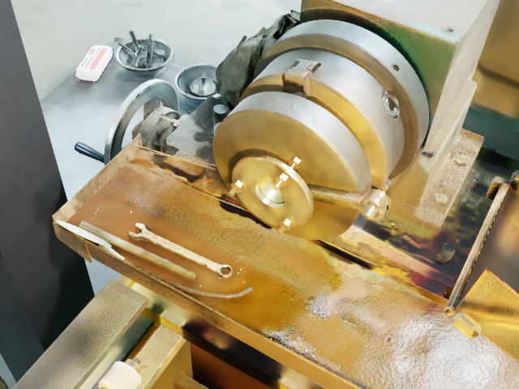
(1) Is the straight metal rod seen at (145, 256) farther from the camera than the metal bowl seen at (135, 54), or is it the other way around?
1) the straight metal rod
2) the metal bowl
Solution: 2)
(2) Quick check: width of the metal bowl seen at (135, 54)?
1) 17.0 centimeters
2) 9.6 centimeters
Solution: 1)
(3) How far would I have to move to get from the lathe chuck seen at (331, 121) to the straight metal rod seen at (145, 256) in a straight line?
1) 18.7 centimeters
2) 12.1 centimeters
3) 29.0 centimeters
Solution: 3)
(4) The metal bowl seen at (135, 54) to the combination wrench seen at (216, 267), how far?
1) 95.3 centimeters
2) 256.1 centimeters
3) 419.9 centimeters
4) 156.2 centimeters
Solution: 4)
